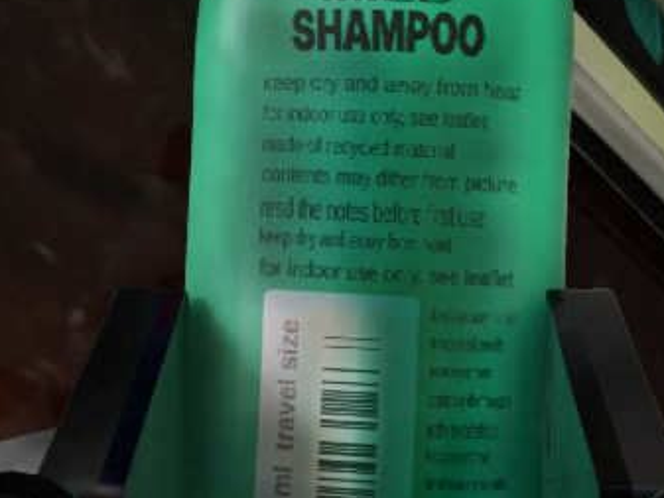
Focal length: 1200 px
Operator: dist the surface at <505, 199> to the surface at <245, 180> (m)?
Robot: 0.026 metres
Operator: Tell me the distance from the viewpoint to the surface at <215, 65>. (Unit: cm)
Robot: It's roughly 12.4 centimetres from the lens.
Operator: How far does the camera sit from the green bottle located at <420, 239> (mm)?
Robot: Approximately 119 millimetres.
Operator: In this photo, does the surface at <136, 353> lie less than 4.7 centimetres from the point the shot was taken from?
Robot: No.
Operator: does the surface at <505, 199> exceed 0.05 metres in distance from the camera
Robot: Yes.
